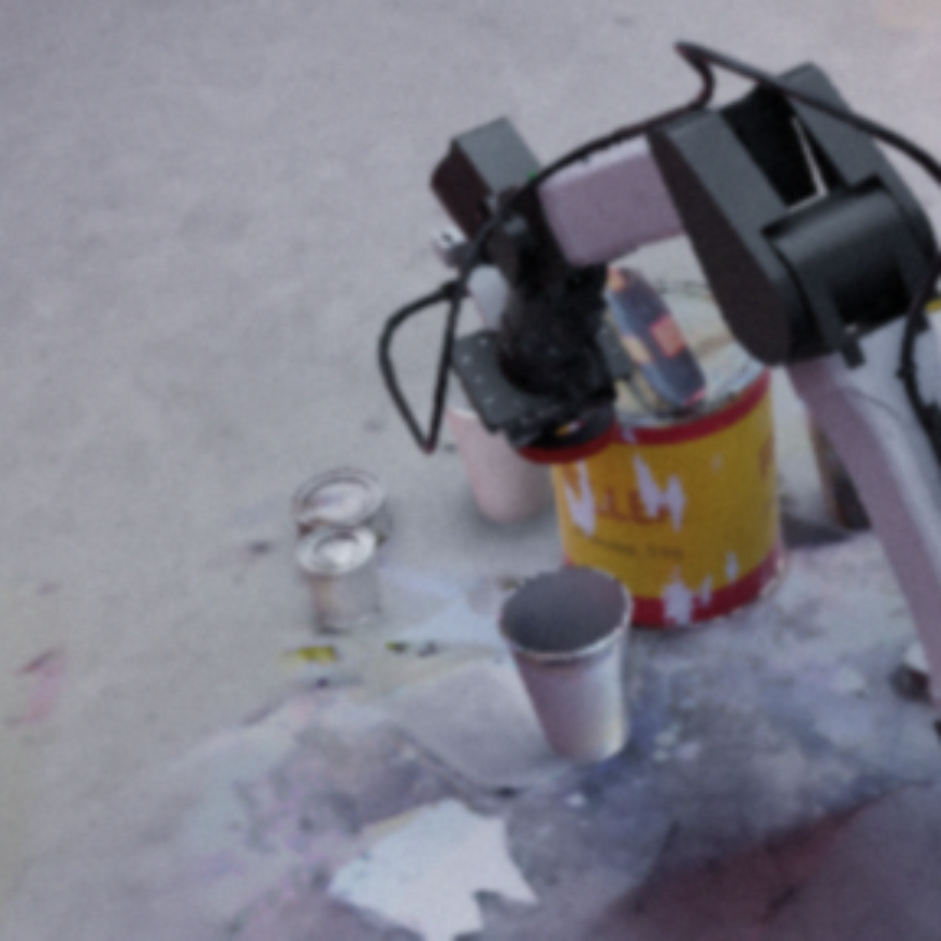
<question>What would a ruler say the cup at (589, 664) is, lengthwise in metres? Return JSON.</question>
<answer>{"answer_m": 0.13}</answer>
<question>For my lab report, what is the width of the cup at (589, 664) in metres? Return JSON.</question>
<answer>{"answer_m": 0.08}</answer>
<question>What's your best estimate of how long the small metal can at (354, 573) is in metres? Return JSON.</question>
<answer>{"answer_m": 0.08}</answer>
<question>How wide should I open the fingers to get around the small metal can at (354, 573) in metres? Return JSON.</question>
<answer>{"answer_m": 0.05}</answer>
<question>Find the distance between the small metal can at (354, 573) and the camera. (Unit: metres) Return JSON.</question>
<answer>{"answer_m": 1.67}</answer>
